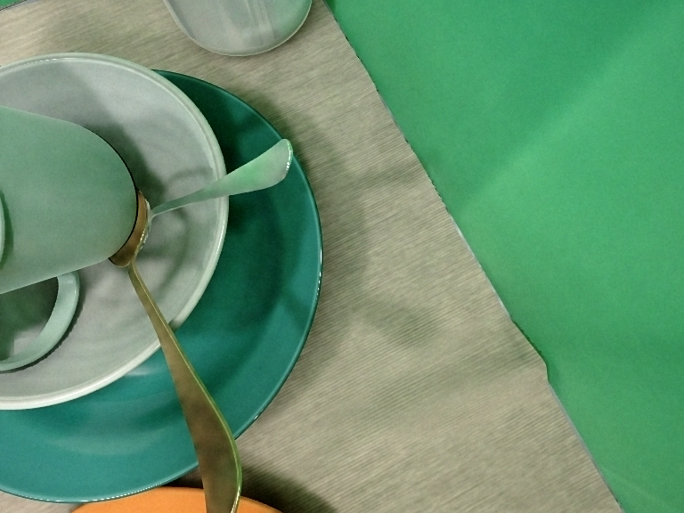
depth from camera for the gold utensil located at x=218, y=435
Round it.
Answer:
roughly 10 centimetres
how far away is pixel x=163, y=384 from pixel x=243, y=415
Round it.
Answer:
roughly 7 centimetres
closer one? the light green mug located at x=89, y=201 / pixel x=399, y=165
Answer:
the light green mug located at x=89, y=201
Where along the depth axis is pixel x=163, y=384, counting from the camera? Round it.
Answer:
roughly 20 centimetres
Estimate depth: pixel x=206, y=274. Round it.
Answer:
roughly 14 centimetres
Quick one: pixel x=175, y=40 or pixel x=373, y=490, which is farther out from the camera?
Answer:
pixel x=175, y=40
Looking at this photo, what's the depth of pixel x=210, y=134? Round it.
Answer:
roughly 16 centimetres
